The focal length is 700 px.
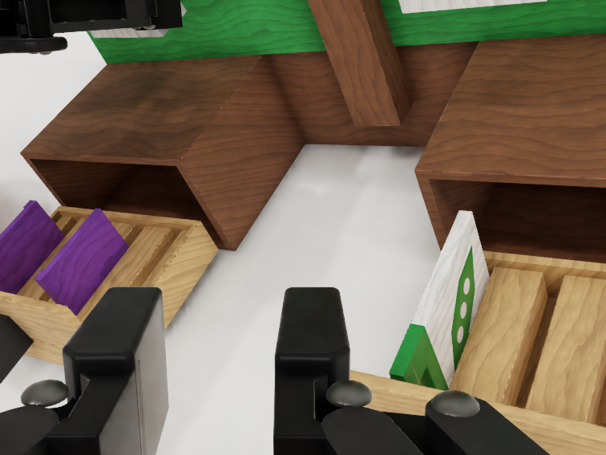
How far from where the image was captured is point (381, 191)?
1.183 ft

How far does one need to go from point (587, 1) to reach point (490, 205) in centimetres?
9.5

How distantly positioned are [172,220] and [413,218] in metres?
0.12

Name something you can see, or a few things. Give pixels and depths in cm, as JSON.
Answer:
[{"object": "purple rectangular card", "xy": [65, 277], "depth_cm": 33.2}]

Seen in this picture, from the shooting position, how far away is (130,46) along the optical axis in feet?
1.35

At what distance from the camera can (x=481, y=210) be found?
0.31m

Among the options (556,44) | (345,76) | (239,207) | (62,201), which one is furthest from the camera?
(62,201)

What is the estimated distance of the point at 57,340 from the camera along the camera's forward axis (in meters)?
0.31

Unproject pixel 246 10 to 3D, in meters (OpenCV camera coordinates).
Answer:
(-0.029, -0.110, 0.353)

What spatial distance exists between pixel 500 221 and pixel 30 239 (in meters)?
0.24

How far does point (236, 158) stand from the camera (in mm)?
359

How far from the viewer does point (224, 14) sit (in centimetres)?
36.1

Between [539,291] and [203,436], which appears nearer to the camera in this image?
[539,291]

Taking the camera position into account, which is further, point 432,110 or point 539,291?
point 432,110

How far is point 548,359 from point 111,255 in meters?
0.22

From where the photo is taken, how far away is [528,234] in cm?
29.8

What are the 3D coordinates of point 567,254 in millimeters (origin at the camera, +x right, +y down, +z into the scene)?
(108, 11, 284)

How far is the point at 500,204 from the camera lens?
31.7 cm
